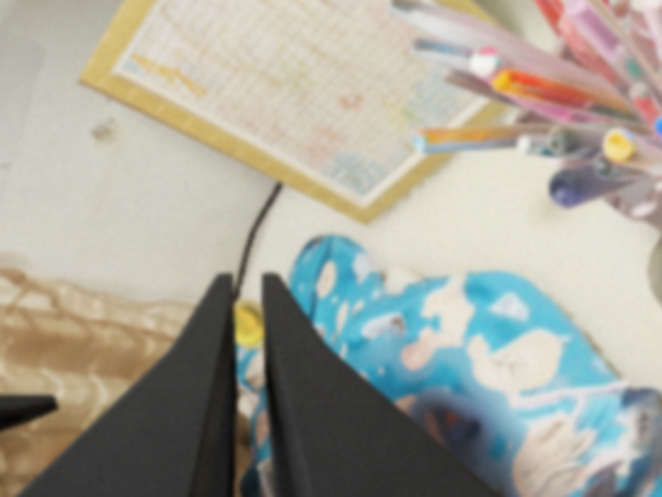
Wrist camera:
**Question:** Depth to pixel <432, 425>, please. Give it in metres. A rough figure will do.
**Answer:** about 0.35 metres

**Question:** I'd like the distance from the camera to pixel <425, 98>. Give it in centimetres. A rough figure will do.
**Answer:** about 37 centimetres

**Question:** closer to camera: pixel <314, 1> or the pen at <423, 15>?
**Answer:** the pen at <423, 15>

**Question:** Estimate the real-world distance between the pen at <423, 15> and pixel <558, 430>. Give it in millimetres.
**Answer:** about 215 millimetres

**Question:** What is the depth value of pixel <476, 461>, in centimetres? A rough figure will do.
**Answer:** about 32 centimetres

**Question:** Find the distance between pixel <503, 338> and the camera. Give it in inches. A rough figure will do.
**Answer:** about 13 inches

